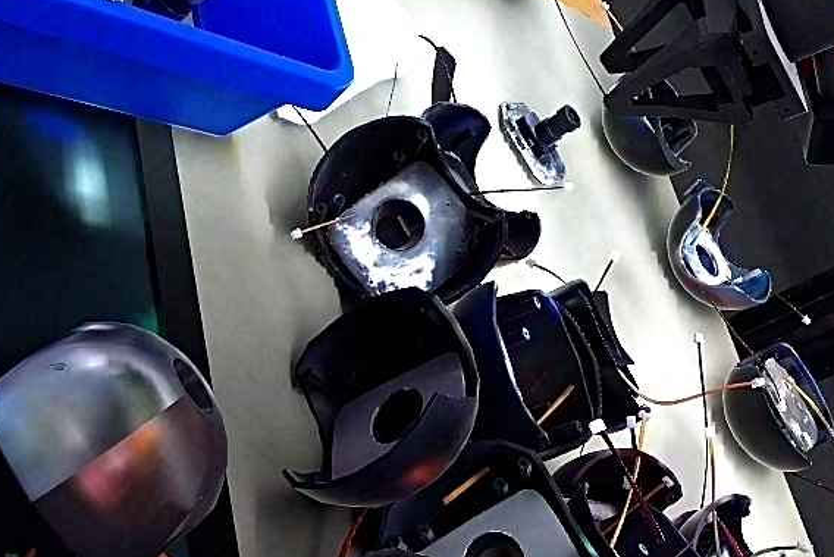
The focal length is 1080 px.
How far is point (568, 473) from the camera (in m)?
0.448
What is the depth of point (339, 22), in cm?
43.9
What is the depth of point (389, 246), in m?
0.510
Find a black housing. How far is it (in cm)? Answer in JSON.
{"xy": [699, 278], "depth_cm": 71.0}
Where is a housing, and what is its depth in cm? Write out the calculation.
Pixel: (151, 457)
Opposite edges: (51, 341), (181, 537)
Size in the image = sqrt((181 - 51)^2 + (537 - 341)^2) = 235 px
Real size ≈ 6.9 cm
Depth = focal length * real size / size in the image = 1080 * 6.9 / 235 = 31.7 cm
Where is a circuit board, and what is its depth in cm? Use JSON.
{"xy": [544, 160], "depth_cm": 65.8}
